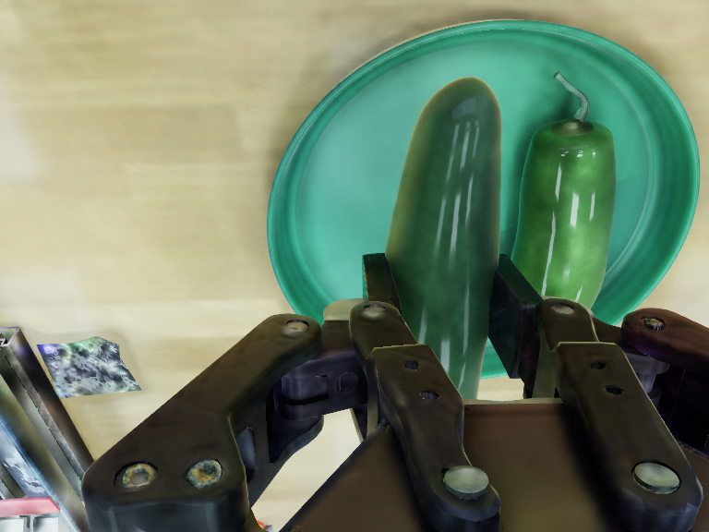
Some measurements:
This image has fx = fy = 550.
1. What is the distance between point (430, 389) and the green vegetable @ (577, 204), measured point to point in cm? Format: JSON
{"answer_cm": 14.9}
2. Quick one: depth of point (111, 11) in cm? Format: JSON
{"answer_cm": 20.3}
3. What's the 3D distance point (533, 200) to point (401, 217) in cm? Format: JSON
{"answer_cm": 9.4}
4. How far is point (63, 21) away from point (671, 216) in cm? Format: JSON
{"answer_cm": 26.5}
5. Does point (63, 21) appear deeper in the image than point (671, 216)? Format: JSON
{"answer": false}
6. Quick one: depth of the green vegetable @ (577, 204) in cm? Format: JSON
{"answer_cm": 21.3}
7. Please determine whether point (533, 200) is closer to the camera than point (401, 217). Format: JSON
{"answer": false}
8. 41cm: is point (596, 252) farther than that from the camera? Format: JSON
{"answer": false}
